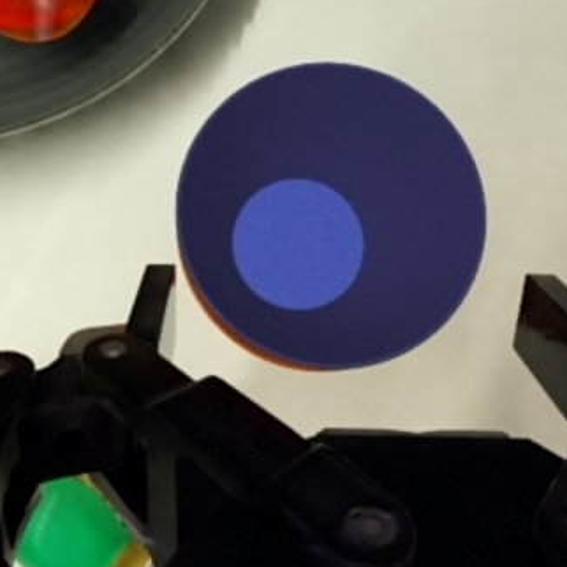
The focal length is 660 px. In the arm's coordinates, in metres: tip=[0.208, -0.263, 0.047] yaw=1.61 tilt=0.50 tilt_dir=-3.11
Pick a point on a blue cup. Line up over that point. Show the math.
Blue cup: at (342, 199)
Spot straight below the gripper: (310, 291)
Offset right in the picture ≈ 0.011 m
Offset up in the picture ≈ 0.035 m
Picture right, in the arm's axes = (cos(yaw), sin(yaw)) = (cos(1.61), sin(1.61)) = (-0.039, 0.999)
Picture up, in the arm's axes = (-sin(yaw), cos(yaw)) = (-0.999, -0.039)
Move = offset right × picture right + offset up × picture up = 0.011 × (-0.039, 0.999) + 0.035 × (-0.999, -0.039) = (-0.035, 0.010) m
New position = tip + move = (0.208, -0.263) + (-0.035, 0.010) = (0.173, -0.253) m
Length of the move = √((-0.035)² + 0.010²) = 0.036 m
Lined up already (within 0.02 m)? 0.036 ≥ 0.02, so no
